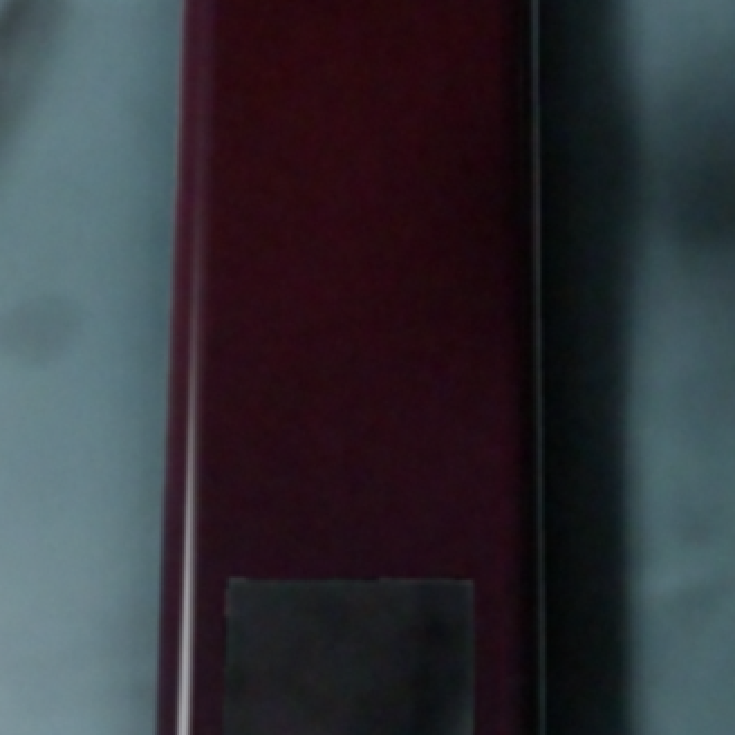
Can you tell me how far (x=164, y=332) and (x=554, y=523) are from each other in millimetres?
58

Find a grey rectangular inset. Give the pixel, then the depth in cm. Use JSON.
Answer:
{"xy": [317, 680], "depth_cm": 14.9}

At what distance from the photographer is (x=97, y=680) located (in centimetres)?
16.8

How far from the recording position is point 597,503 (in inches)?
6.67

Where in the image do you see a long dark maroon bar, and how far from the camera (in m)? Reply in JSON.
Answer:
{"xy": [287, 366], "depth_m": 0.152}

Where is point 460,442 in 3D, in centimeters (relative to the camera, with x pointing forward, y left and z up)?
(15.1, -1.1, -0.9)

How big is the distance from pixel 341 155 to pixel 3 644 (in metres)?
0.077

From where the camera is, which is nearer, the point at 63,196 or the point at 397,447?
the point at 397,447

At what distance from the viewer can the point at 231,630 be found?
15.0 centimetres

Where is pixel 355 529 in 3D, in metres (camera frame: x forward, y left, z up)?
(0.151, 0.001, -0.019)

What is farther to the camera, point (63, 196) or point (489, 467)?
point (63, 196)

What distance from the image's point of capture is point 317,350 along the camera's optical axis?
6.00 inches

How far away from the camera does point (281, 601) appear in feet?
0.492

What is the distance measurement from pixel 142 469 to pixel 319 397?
0.032 metres

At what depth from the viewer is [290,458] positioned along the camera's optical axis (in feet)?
0.497

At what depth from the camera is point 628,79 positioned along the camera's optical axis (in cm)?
17.4

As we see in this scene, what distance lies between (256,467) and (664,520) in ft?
0.184

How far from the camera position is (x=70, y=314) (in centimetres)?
17.2
